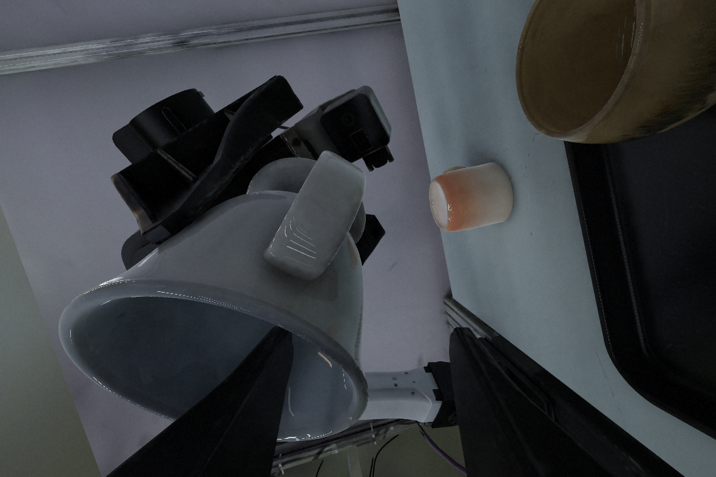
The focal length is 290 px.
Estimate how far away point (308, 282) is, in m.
0.079
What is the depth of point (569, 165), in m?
0.250
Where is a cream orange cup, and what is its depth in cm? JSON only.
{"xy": [463, 197], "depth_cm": 37.1}
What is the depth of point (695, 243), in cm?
19.3
